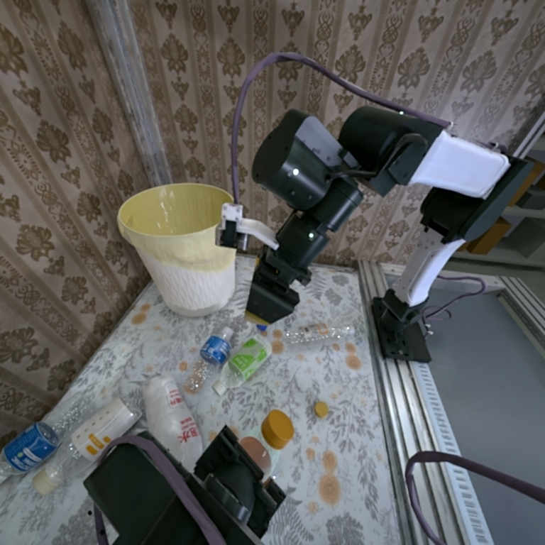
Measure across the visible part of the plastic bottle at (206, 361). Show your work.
Actual size ≈ 5.7 cm
Edges: (197, 355), (217, 368)
Apparent size = √((217 - 197)² + (368 - 355)²) = 24 px
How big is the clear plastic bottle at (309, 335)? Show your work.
Actual size ≈ 16.8 cm
Edges: (287, 339), (348, 329)
Apparent size = √((348 - 287)² + (339 - 329)²) = 62 px
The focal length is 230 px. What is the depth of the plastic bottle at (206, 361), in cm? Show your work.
Distance from the camera = focal length × actual size / apparent size = 230 × 5.7 / 24 = 54.6 cm
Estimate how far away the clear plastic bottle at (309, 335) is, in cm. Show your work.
Distance from the camera = focal length × actual size / apparent size = 230 × 16.8 / 62 = 62.3 cm
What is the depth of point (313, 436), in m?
0.475
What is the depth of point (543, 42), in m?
0.467
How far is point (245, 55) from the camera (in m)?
0.543
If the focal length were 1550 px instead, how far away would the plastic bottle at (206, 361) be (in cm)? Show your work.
Distance from the camera = focal length × actual size / apparent size = 1550 × 5.7 / 24 = 368.1 cm
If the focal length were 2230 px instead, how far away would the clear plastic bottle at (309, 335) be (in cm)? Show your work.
Distance from the camera = focal length × actual size / apparent size = 2230 × 16.8 / 62 = 604.3 cm
